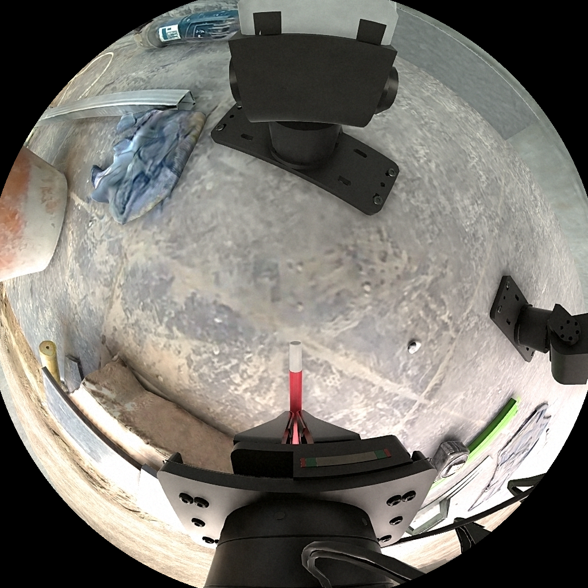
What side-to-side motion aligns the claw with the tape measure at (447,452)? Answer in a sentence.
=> I need to move sideways to line up with the tape measure at (447,452), and the move is 22.6 centimeters right.
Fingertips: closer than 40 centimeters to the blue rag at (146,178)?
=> Yep.
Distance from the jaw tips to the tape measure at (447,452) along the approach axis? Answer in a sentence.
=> Along the gripper's pointing direction, the tape measure at (447,452) lies ahead of the fingertips by 5.5 centimeters.
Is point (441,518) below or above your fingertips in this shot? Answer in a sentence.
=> Point (441,518) appears below the fingertips in the shot.
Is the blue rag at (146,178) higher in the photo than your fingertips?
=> Yep.
